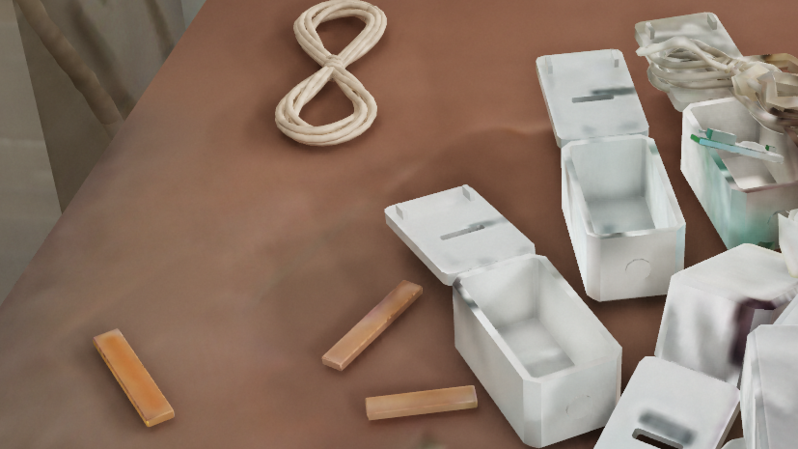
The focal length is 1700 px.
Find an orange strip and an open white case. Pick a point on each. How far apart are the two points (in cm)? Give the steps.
Orange strip: at (420, 403), depth ≈ 24.1 cm
Open white case: at (616, 221), depth ≈ 27.4 cm
Difference across the image ≈ 4.1 cm
Depth difference = 27.4 − 24.1 = 3.3 cm
Distance = √(difference across the image² + depth difference²) = √(4.1² + 3.3²) = 5.3 cm
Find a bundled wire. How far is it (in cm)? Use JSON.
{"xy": [657, 57], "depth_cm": 28.3}
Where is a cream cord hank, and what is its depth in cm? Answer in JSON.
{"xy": [370, 14], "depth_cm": 32.9}
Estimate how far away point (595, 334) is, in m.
0.236
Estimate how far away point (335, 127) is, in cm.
29.8
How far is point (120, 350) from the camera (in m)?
0.254
